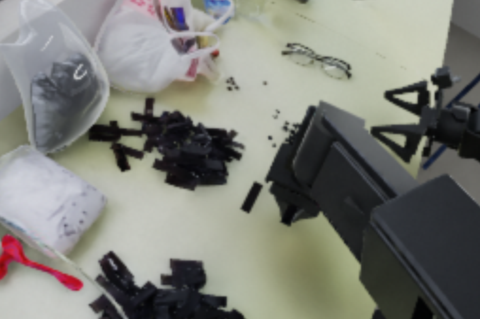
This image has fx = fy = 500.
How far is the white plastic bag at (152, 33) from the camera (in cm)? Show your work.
Actual size ≈ 18.8 cm
Edges: (105, 18), (211, 53)
Size in the image = √((211 − 105)² + (53 − 18)²) = 112 px
Distance from the camera = focal length × actual size / size in the image = 500 × 18.8 / 112 = 83.9 cm
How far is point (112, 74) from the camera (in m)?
0.798
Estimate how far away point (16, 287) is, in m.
0.568
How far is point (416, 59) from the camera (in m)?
1.037
